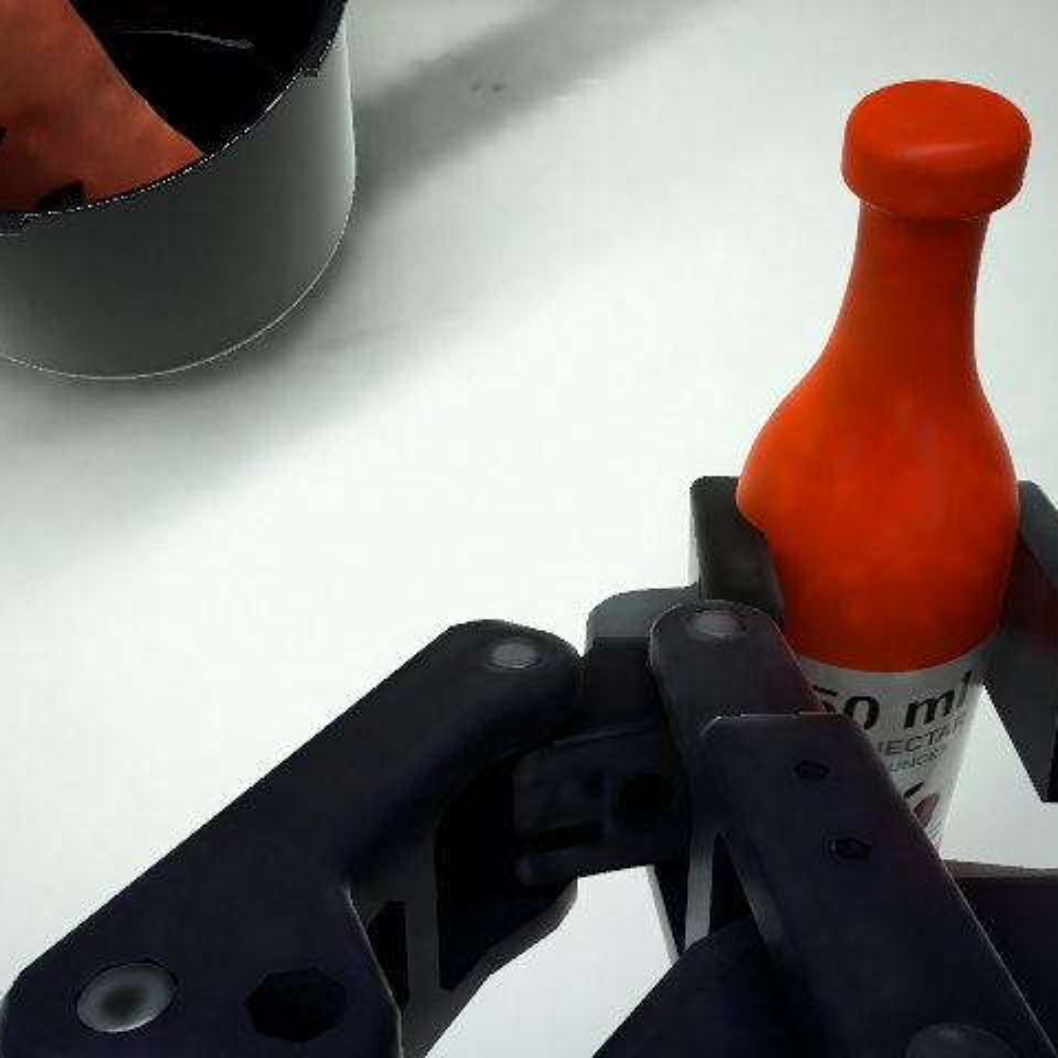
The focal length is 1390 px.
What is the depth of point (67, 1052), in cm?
7.8
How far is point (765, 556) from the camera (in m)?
0.144
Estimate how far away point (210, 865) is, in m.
0.093
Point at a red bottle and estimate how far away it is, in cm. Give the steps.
Position in the image: (898, 651)
Edges: (763, 425), (1015, 482)
Apparent size = sqrt((1015 - 763)^2 + (482 - 425)^2) = 258 px
Actual size: about 2.7 cm
Distance = focal length * actual size / apparent size = 1390 * 2.7 / 258 = 14.5 cm
